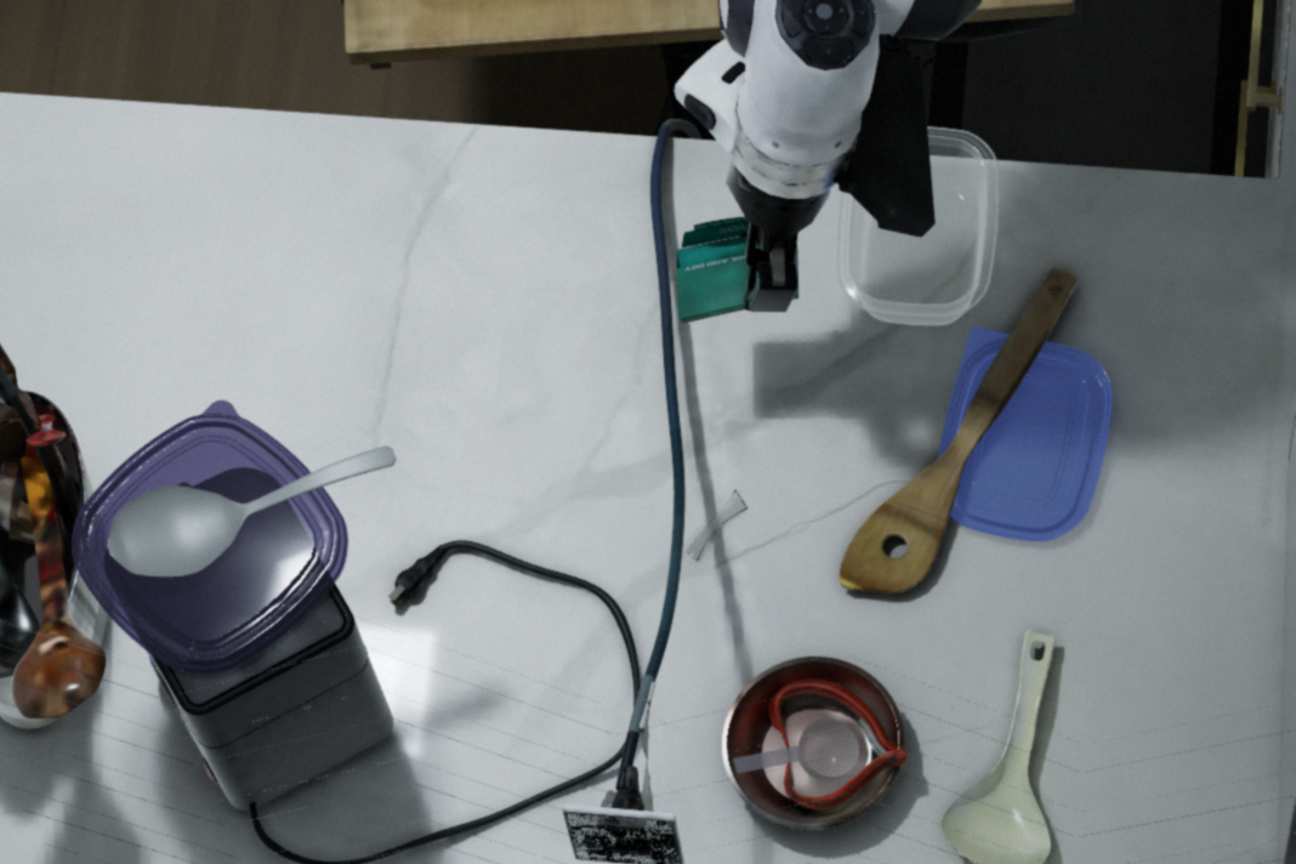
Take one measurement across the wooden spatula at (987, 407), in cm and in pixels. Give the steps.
Actual size ≈ 29.6 cm
Opposite edges: (866, 590), (1076, 276)
Apparent size = √((1076 − 866)² + (590 − 276)²) = 378 px
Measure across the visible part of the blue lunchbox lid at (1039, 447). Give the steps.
Actual size ≈ 15.9 cm
Opposite edges: (1009, 538), (1073, 347)
Apparent size = √((1073 − 1009)² + (538 − 347)²) = 201 px
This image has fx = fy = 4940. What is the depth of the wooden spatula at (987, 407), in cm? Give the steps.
Distance from the camera = focal length × actual size / apparent size = 4940 × 29.6 / 378 = 386.8 cm
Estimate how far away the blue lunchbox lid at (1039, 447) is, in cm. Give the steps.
Distance from the camera = focal length × actual size / apparent size = 4940 × 15.9 / 201 = 390.8 cm
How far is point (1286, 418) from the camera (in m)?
3.722
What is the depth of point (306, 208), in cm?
384.8
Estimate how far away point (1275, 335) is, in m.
3.745
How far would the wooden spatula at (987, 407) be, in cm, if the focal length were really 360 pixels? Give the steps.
Distance from the camera = focal length × actual size / apparent size = 360 × 29.6 / 378 = 28.2 cm
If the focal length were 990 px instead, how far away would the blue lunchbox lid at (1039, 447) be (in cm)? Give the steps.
Distance from the camera = focal length × actual size / apparent size = 990 × 15.9 / 201 = 78.3 cm
